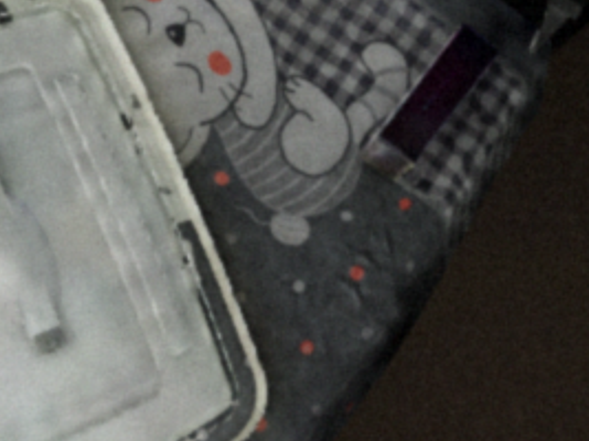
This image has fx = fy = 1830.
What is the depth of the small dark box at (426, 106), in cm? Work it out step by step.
Physical span ≈ 13.0 cm
Opposite edges: (379, 169), (481, 35)
Span in the image = √((481 − 379)² + (169 − 35)²) = 168 px
Depth = focal length × physical span ÷ span in the image = 1830 × 13.0 ÷ 168 = 141.6 cm
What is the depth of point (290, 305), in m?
1.39
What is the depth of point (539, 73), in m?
1.51
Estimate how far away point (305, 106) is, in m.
1.44
